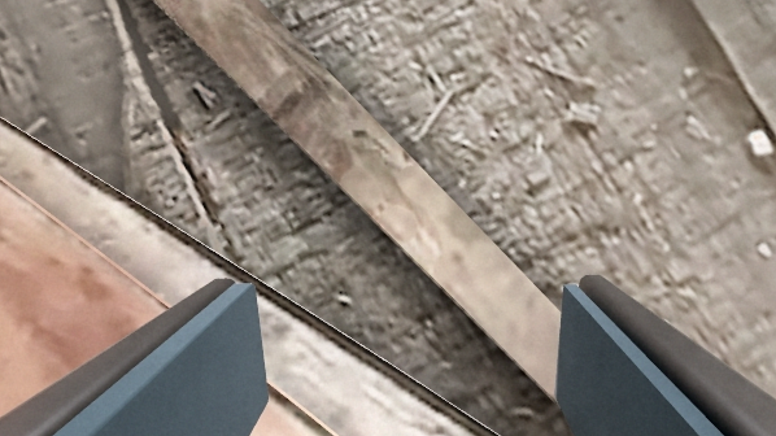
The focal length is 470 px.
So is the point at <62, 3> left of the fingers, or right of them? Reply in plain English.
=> To bring the tool in line with the point at <62, 3>, nudge it left.
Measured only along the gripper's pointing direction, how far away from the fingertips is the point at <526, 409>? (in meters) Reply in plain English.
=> Ignoring sideways offset, the point at <526, 409> is ahead of the fingertips along the gripper's axis by 0.069 meters.
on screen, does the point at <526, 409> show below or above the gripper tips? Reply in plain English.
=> In the image, the point at <526, 409> is below the gripper tips.
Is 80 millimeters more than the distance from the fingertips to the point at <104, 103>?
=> No.
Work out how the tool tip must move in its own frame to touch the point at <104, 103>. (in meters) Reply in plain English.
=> In the end effector's own frame, reaching the point at <104, 103> takes a move of 0.113 meters left, 0.042 meters up and 0.111 meters forward.
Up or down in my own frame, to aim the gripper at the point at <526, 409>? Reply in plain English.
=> In the gripper's frame, the vertical direction toward the point at <526, 409> is down.
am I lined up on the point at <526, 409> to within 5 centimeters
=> No.
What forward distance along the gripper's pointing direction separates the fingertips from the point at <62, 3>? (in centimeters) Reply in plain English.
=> The remaining forward travel before the fingers are even with the point at <62, 3> is 12.7 centimeters.
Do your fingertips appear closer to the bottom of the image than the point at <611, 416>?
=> No.
